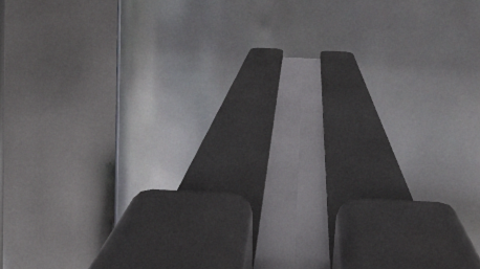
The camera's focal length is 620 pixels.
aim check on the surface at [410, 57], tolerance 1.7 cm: no
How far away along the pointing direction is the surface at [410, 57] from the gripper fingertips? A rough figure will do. approx. 8 cm
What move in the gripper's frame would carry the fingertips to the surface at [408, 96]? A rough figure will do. 3 cm to the right, then 3 cm down, then 8 cm forward
